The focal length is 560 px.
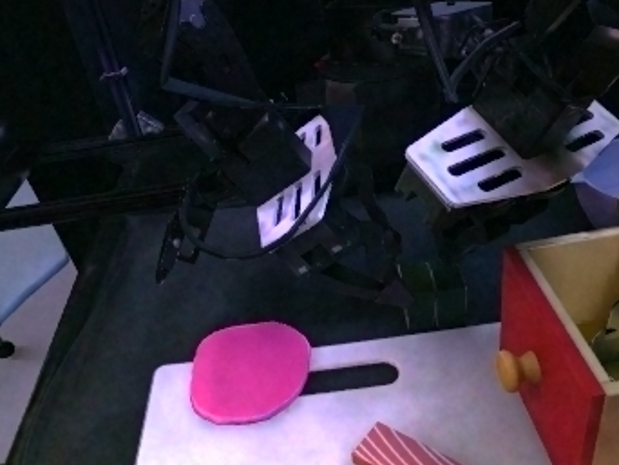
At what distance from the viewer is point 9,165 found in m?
0.72

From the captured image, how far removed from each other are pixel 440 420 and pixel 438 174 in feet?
0.54

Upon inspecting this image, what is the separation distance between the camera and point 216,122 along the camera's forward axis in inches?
12.39

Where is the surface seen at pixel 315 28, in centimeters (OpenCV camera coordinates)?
(0.7, -27.5, 76.0)

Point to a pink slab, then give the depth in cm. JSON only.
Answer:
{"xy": [238, 368], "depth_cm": 40.6}

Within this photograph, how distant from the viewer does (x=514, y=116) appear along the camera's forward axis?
0.31 m

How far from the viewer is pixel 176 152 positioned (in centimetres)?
75.3

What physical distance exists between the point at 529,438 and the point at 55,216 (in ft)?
1.76

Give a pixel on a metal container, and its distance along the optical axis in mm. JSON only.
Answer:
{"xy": [612, 346], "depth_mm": 364}

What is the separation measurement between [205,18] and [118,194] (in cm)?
37.8

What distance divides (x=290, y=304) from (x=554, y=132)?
0.25 metres

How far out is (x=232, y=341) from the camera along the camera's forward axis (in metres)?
0.43

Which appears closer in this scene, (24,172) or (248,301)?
(248,301)

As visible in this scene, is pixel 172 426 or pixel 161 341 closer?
pixel 172 426

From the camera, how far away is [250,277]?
0.51 m

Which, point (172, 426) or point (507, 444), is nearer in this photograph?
point (507, 444)

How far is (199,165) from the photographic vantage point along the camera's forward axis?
2.339 ft

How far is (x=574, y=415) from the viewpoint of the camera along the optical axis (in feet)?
0.92

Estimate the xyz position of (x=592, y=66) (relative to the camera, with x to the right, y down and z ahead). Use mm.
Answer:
(132, -78, 269)
